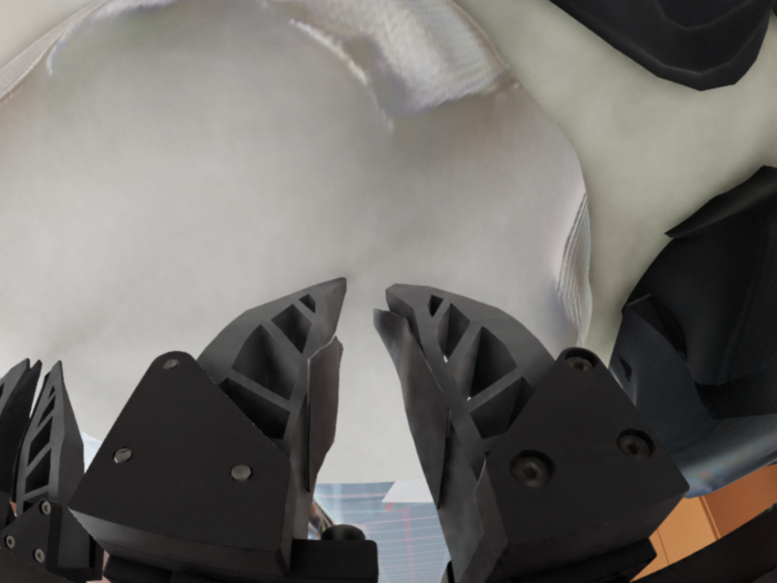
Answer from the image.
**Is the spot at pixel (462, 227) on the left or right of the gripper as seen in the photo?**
right

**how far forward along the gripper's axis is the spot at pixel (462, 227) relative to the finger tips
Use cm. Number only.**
0.6

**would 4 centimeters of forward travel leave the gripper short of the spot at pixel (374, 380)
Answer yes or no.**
No

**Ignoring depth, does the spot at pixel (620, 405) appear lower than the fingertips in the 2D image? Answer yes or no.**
Yes

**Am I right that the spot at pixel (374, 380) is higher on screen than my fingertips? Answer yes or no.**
No

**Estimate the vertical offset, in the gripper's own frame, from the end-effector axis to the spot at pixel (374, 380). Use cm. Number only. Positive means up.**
-4.4

